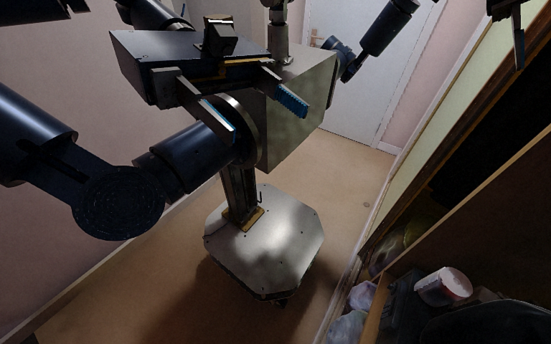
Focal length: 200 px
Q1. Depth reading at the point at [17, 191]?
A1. 834 mm.

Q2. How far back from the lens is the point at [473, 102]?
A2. 548 mm.

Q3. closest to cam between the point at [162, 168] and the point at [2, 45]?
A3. The point at [162, 168].

